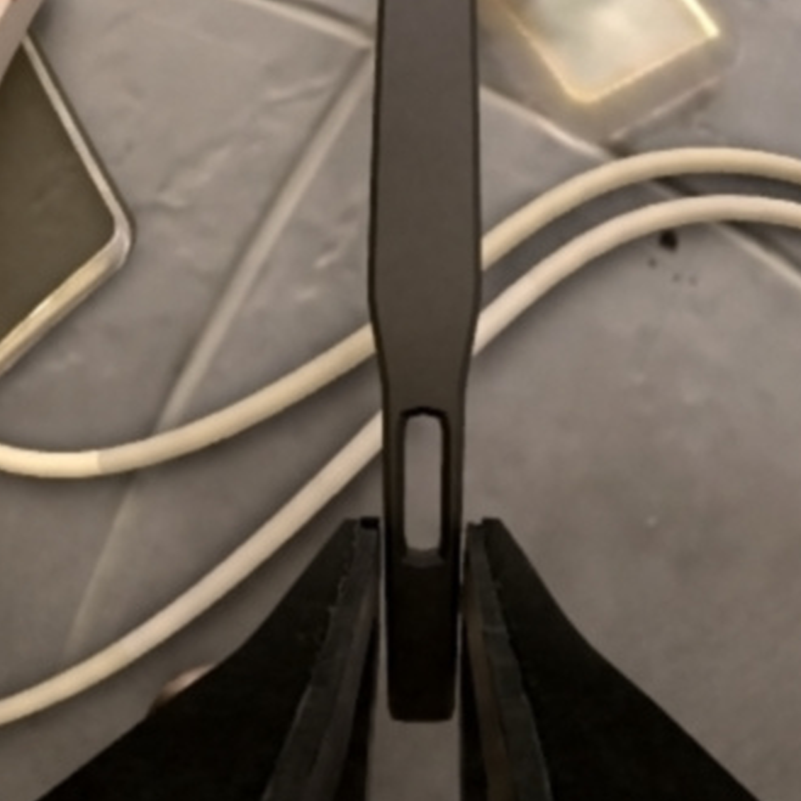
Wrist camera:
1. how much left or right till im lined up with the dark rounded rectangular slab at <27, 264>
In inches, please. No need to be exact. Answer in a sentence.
For the fingers to line up with the dark rounded rectangular slab at <27, 264>, the hand should shift 6 in to the left.
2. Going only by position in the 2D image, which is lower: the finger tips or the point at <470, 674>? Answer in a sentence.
The point at <470, 674> is lower in the 2D image.
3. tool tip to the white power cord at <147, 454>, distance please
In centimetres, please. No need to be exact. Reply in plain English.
Straight-line range from the fingertips to the white power cord at <147, 454>: 14 cm.
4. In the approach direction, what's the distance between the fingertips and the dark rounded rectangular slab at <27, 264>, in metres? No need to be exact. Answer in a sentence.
The forward offset of the dark rounded rectangular slab at <27, 264> from the gripper's fingertips along the tool axis is 0.14 m.
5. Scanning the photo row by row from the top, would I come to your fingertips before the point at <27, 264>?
No.
